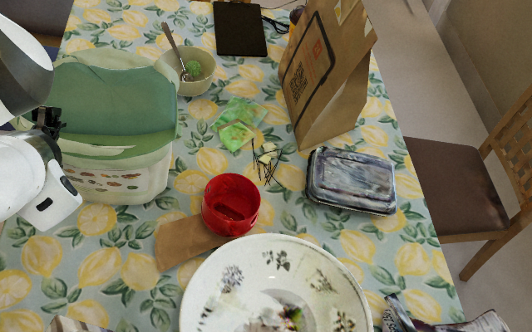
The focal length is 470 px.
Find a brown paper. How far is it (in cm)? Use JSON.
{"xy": [184, 233], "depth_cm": 93.9}
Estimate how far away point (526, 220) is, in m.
1.468
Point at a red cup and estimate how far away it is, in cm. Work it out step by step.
Position in the image: (230, 208)
Edges: (223, 237), (237, 174)
Apparent size = √((237 − 223)² + (237 − 174)²) = 65 px
Real size ≈ 13.6 cm
Depth = focal length × real size ÷ apparent size = 470 × 13.6 ÷ 65 = 98.3 cm
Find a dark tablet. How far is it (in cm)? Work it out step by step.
Position in the image: (240, 40)
Edges: (214, 29), (263, 29)
Apparent size = 263 − 214 = 49 px
Real size ≈ 14.9 cm
Depth = focal length × real size ÷ apparent size = 470 × 14.9 ÷ 49 = 142.9 cm
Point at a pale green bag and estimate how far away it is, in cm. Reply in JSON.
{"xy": [133, 61], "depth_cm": 87.6}
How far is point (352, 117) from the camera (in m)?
1.154
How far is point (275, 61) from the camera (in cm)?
133.8
